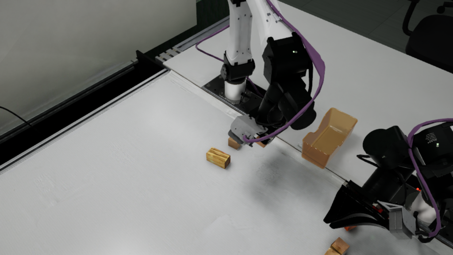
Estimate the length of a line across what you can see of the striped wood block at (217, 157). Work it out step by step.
Real size ≈ 6.7 cm
Endpoints: (207, 152), (229, 163)
Apparent size = √((229 − 207)² + (163 − 152)²) = 25 px
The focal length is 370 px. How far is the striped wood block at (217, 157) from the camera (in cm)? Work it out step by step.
Depth = focal length × real size / apparent size = 370 × 6.7 / 25 = 99.2 cm
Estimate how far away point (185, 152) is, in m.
1.02
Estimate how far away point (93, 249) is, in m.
0.83
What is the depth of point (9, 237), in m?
0.85
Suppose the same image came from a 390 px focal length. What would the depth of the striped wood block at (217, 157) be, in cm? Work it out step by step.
Depth = focal length × real size / apparent size = 390 × 6.7 / 25 = 104.5 cm
